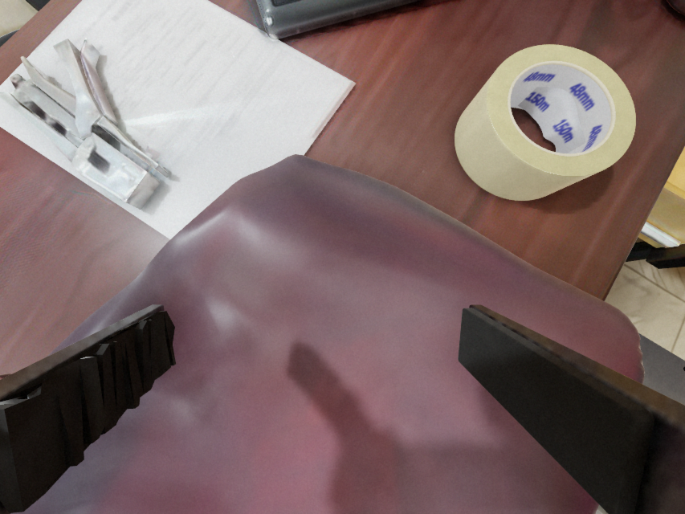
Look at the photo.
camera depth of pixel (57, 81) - 22.1 centimetres
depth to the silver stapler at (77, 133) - 19.9 centimetres
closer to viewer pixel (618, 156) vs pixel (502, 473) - pixel (502, 473)
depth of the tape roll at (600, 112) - 22.6 centimetres
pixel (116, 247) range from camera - 20.5 centimetres
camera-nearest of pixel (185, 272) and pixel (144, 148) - pixel (185, 272)
